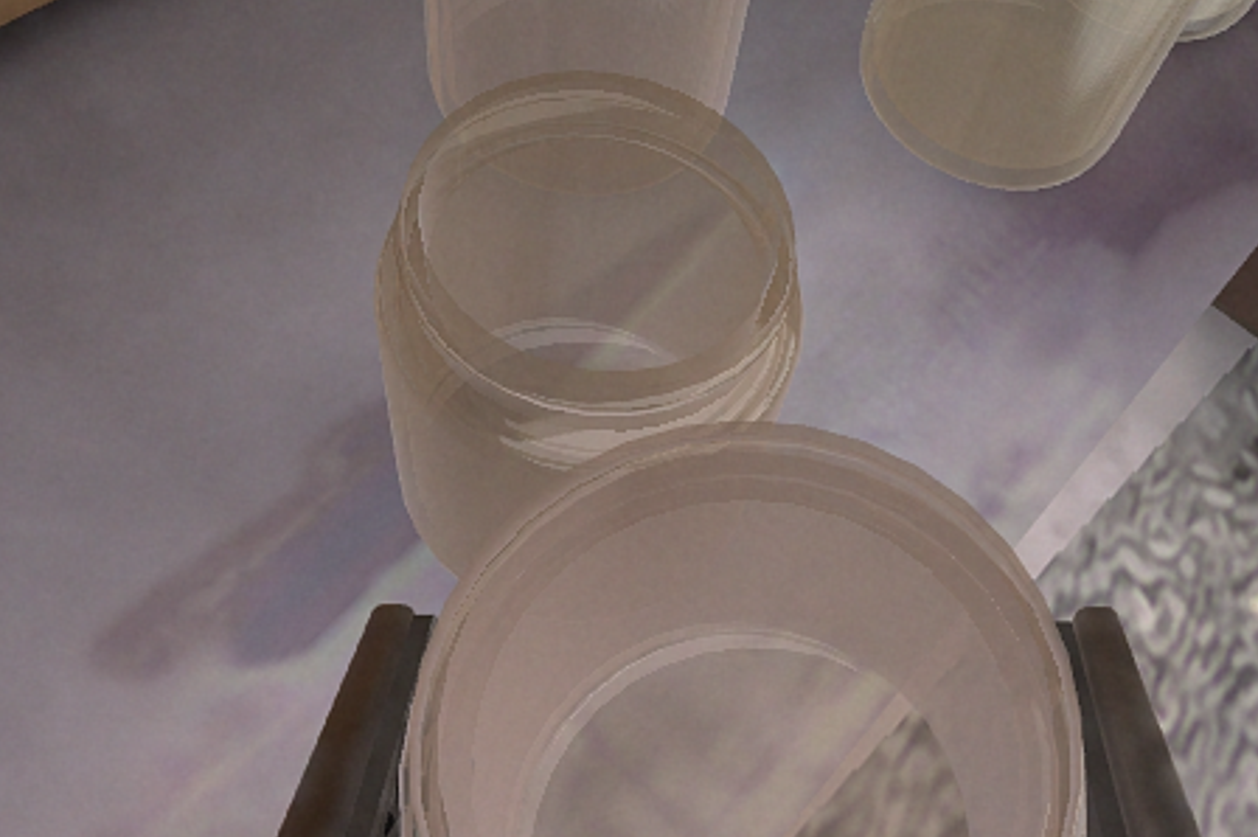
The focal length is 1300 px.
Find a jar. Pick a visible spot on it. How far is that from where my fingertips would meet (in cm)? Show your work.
Where the fingertips would meet: at (745, 699), depth ≈ 13.3 cm
Jar: at (734, 675), depth ≈ 16.6 cm
Forward = object depth - fingertip depth = 16.6 - 13.3 = 3.3 cm
Right of the fingertips ≈ -0.2 cm
Down from the fingertips ≈ 0.1 cm
Straight-line distance = √(forward² + right² + down²) = √(3.3² + (-0.2)² + 0.1²) = 3.3 cm
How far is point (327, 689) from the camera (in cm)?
20.8
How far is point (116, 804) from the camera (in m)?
0.195
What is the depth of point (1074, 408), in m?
0.257
